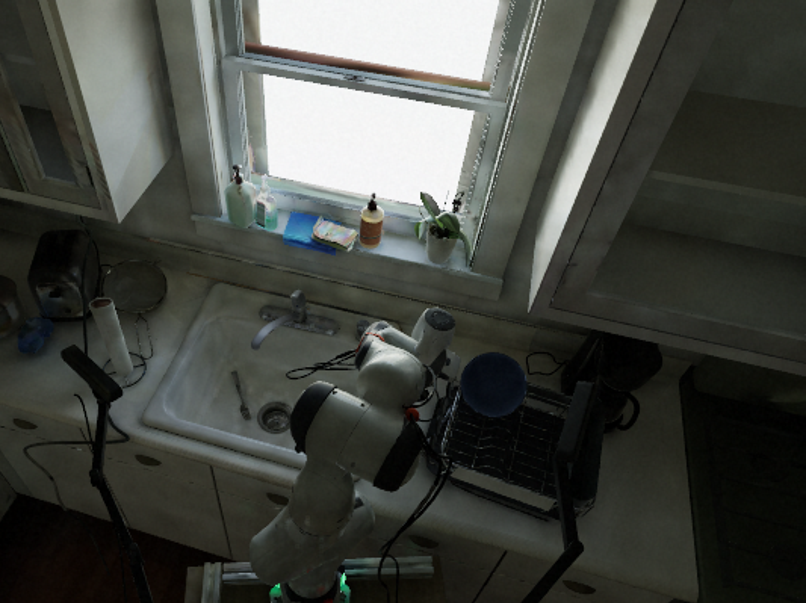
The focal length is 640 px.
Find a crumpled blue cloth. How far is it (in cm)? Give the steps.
Location: (29, 334)
Endpoints: (21, 351), (44, 318)
Size in pixels = √((44 - 21)² + (351 - 318)²) = 40 px
Actual size ≈ 11.5 cm
Depth = focal length × actual size / size in pixels = 640 × 11.5 / 40 = 184.0 cm
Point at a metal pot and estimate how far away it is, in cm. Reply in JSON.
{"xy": [6, 324], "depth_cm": 190.3}
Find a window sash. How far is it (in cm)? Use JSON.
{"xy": [235, 105], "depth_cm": 172.2}
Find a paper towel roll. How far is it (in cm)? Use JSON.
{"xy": [102, 307], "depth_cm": 164.4}
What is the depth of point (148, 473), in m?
1.914
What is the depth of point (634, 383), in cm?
156.3
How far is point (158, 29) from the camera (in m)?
1.542
